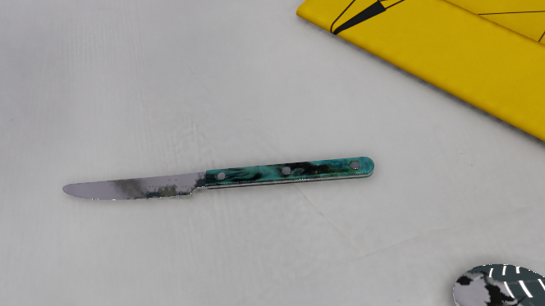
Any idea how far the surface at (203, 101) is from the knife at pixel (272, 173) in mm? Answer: 97
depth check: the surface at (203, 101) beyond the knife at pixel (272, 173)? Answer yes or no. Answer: Yes.
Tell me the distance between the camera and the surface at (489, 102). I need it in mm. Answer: 313
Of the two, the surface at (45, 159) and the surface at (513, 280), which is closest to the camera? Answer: surface at (513, 280)
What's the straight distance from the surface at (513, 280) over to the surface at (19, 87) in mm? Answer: 427
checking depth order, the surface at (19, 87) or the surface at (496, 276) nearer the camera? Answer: surface at (496, 276)
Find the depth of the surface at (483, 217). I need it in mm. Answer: 285
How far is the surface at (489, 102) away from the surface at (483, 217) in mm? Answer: 81
